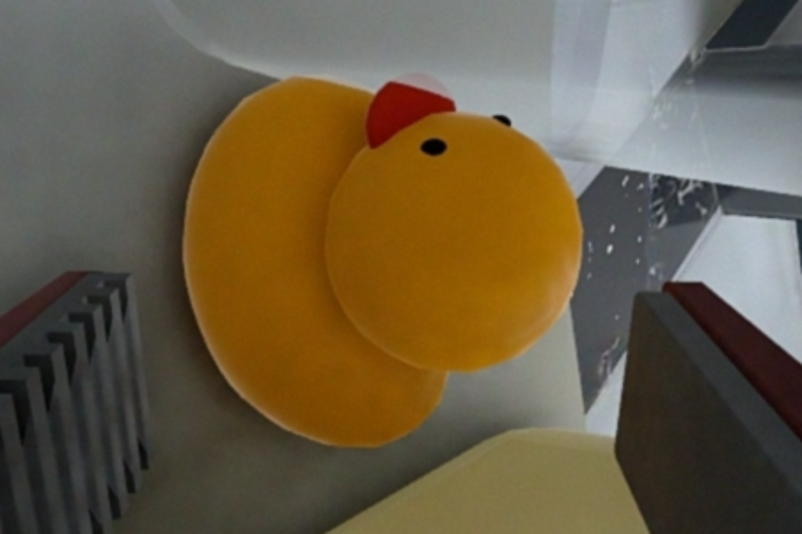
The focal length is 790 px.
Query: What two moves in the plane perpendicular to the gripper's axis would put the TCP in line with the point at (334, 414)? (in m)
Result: It's 0.007 m left and 0.017 m down.
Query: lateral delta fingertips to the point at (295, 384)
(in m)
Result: Looks like 0.012 m left.
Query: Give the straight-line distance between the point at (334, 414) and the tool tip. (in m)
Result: Around 0.028 m to the point at (334, 414).
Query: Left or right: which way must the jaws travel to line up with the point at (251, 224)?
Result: Left, no doubt.
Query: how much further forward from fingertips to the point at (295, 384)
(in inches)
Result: 0.7 in.
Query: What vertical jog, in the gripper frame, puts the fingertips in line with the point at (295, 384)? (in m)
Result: It's 0.011 m down.
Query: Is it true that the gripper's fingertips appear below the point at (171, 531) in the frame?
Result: No.
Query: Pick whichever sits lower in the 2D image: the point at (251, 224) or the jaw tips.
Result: In the 2D image, the jaw tips appear lower than the point at (251, 224).
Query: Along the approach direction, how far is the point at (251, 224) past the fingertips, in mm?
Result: Approx. 20 mm.
